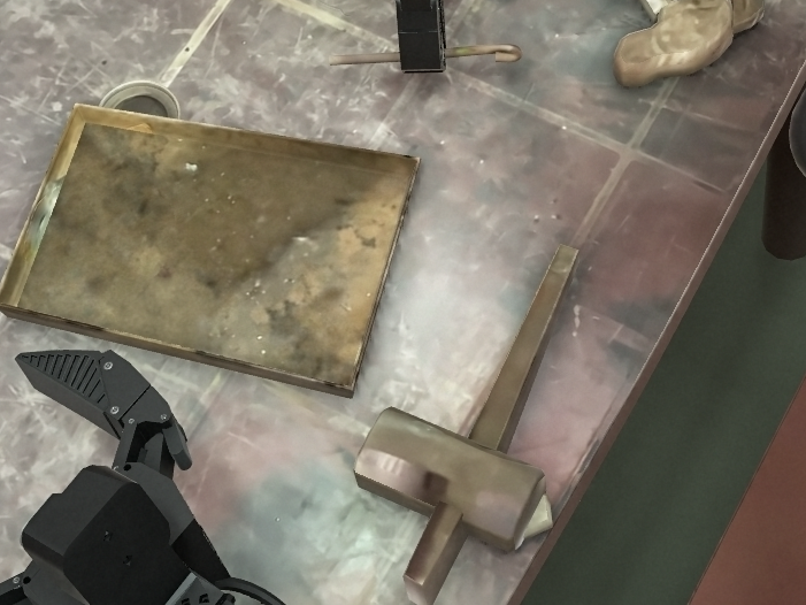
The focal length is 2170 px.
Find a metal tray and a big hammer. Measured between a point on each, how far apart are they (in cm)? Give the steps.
Metal tray: at (198, 284), depth ≈ 138.5 cm
Big hammer: at (391, 450), depth ≈ 128.2 cm
Difference in the image plane ≈ 15.7 cm
Depth difference = 138.5 - 128.2 = 10.3 cm
Total distance = √(difference in the image plane² + depth difference²) = √(15.7² + 10.3²) = 18.8 cm
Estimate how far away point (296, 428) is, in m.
1.34
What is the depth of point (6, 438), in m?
1.34
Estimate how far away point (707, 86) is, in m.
1.45
